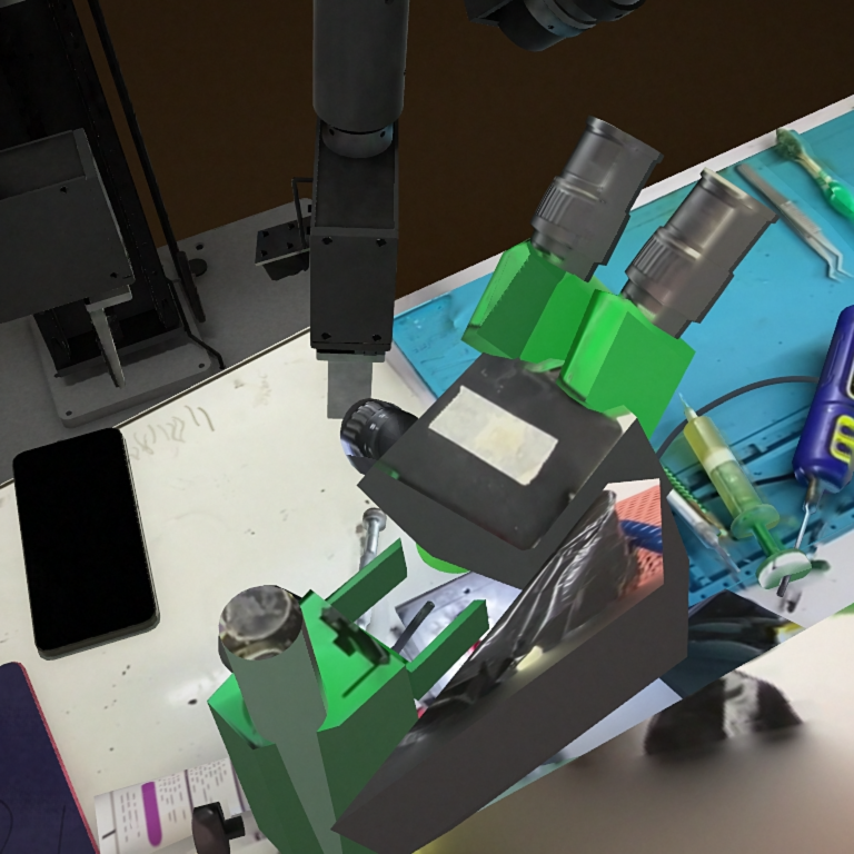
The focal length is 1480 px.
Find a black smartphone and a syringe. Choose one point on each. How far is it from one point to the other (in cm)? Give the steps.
Black smartphone: at (85, 569), depth ~ 91.9 cm
Syringe: at (720, 460), depth ~ 90.8 cm
Offset in the image plane ~ 39.7 cm
Depth offset = 91.9 - 90.8 = 1.1 cm
Distance = sqrt(offset in the image plane**2 + depth offset**2) = sqrt(39.7**2 + 1.1**2) = 39.7 cm
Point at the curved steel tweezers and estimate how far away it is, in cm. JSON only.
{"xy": [826, 241], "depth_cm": 104.0}
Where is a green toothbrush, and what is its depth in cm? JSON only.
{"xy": [844, 188], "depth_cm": 106.3}
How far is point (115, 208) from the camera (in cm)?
148.8
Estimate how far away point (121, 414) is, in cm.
158.0
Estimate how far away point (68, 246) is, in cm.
82.0
